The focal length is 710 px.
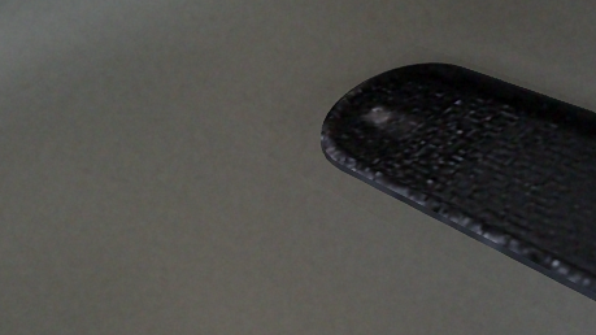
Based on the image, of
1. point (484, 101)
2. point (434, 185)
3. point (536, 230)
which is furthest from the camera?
point (484, 101)

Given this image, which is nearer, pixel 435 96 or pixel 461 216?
pixel 461 216

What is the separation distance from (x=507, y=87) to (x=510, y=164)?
36mm

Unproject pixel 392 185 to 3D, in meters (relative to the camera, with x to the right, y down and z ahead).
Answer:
(0.028, 0.005, 0.206)

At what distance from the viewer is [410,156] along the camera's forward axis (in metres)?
0.216

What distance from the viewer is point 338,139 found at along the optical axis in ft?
0.749

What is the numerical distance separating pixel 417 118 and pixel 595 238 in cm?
7.2

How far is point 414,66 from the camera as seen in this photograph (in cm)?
25.0

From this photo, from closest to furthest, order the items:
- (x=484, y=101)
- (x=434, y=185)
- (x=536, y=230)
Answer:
(x=536, y=230) → (x=434, y=185) → (x=484, y=101)

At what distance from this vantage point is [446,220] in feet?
0.635

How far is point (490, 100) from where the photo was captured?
0.230 meters

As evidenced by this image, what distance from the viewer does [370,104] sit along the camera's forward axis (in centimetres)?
24.1

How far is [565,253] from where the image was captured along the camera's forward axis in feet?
0.580

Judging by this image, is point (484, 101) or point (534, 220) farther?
point (484, 101)

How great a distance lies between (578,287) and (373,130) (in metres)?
0.086

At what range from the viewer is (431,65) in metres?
0.249

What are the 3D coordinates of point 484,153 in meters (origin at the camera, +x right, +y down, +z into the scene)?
(0.057, -0.004, 0.212)

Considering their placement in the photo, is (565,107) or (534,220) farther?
(565,107)

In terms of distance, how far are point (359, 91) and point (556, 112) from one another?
0.066 metres

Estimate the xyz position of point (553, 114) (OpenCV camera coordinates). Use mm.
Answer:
(80, -16, 219)

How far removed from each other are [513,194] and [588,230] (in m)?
0.023

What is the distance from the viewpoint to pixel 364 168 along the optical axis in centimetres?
21.4

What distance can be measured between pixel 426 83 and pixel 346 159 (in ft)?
0.153
